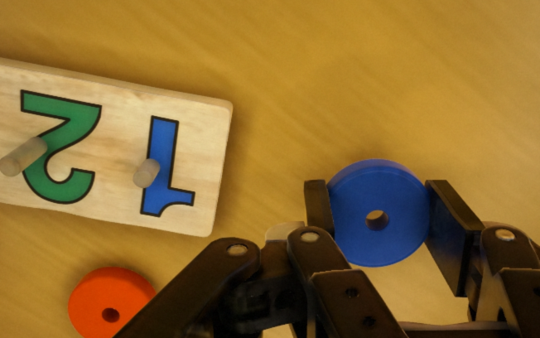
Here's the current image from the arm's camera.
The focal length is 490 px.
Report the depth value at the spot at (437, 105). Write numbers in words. Seven inches.
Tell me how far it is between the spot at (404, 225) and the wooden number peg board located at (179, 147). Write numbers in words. Three inches.
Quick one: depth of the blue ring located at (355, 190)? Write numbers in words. Six inches.
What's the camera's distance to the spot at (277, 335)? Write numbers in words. Nine inches.
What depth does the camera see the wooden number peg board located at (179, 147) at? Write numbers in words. Seven inches.
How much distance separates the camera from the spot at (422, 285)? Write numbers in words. Eight inches.
